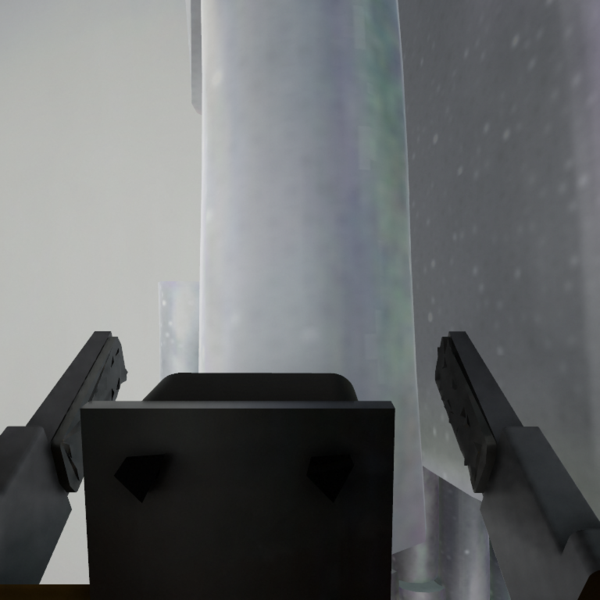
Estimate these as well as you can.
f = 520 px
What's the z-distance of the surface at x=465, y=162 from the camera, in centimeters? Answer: 17.6 cm from the camera.
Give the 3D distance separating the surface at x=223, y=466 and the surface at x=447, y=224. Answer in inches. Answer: Estimated: 6.3 in.
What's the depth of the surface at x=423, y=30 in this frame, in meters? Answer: About 0.211 m from the camera.
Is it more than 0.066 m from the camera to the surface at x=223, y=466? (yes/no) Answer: No
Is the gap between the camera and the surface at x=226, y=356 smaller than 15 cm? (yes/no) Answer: Yes
